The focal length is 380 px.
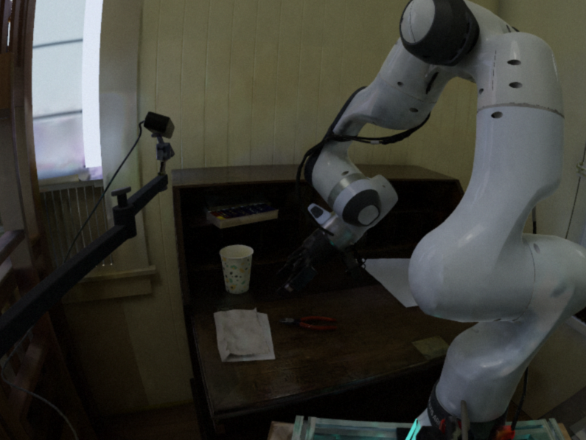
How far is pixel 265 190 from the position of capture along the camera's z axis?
1368 mm

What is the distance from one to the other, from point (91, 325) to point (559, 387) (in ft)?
6.598

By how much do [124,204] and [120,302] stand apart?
3.312ft

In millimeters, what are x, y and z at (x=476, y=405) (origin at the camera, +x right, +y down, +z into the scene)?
(230, 233, 396)

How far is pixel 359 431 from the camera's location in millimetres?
569

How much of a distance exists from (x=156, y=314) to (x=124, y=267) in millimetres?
242

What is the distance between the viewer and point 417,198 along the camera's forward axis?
1.489 m

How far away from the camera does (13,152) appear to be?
0.730 meters

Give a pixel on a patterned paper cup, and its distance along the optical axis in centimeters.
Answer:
(238,265), 93.6 centimeters

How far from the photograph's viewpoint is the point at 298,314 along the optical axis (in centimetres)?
88.8

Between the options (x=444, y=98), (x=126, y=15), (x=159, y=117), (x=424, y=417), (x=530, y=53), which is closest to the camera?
(x=530, y=53)

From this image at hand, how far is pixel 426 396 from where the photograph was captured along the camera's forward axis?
1.306 m

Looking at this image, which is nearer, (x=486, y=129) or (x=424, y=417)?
(x=486, y=129)

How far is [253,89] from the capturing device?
128.0 centimetres

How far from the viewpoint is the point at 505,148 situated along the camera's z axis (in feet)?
1.152

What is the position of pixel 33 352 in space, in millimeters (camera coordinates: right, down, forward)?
(-684, 316, 780)

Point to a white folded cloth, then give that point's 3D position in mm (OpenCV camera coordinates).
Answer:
(236, 325), at (-130, 234, 817)

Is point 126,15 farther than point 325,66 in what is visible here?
No

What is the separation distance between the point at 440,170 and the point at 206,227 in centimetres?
105.9
